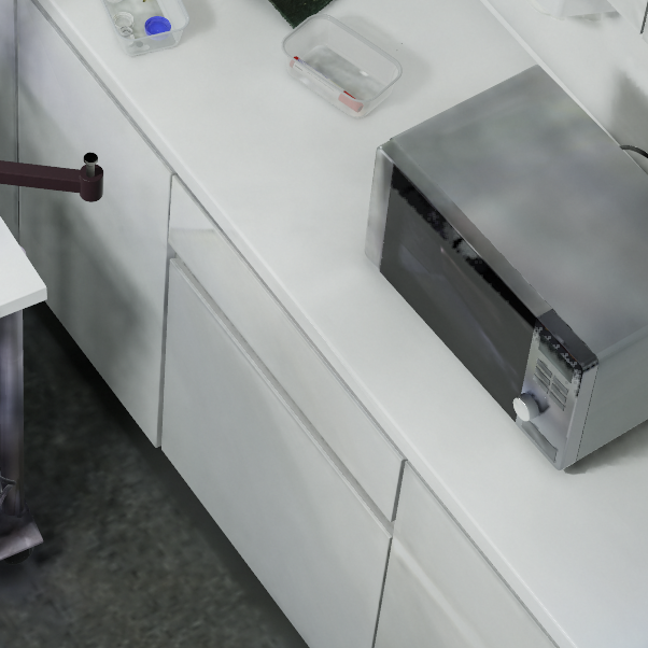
Query: The grey microwave oven near (628, 304) further away than the base cabinet door near (314, 548)? Reply YES or NO.
Result: NO
Query: From where this photo was taken, how far away is the spot at pixel (579, 6)?
Result: 4.15 metres from the camera.
Query: In this picture, how far from the camera is the clear container near (375, 71)?
Result: Maybe 4.42 metres.
Query: Tell me the distance from the viewpoint to the spot at pixel (615, 217).
Result: Roughly 3.97 metres.
Query: From where this photo was taken, how far away is the spot at pixel (421, 354)?
Result: Around 4.12 metres.
